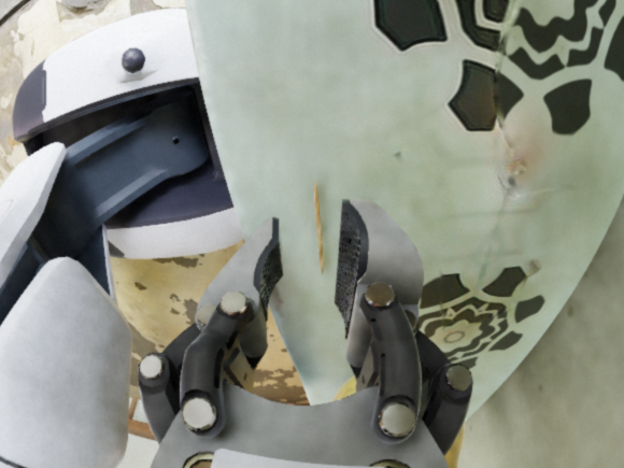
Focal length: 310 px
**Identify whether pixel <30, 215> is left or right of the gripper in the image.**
left

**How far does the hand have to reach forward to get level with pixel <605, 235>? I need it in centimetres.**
2.1 centimetres

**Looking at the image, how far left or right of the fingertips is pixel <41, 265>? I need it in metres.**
left 0.260 metres

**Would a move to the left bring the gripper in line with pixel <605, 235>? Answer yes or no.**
no

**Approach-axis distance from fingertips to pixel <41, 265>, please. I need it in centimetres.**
2.4 centimetres

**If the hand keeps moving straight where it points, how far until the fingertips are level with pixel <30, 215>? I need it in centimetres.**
6.7 centimetres

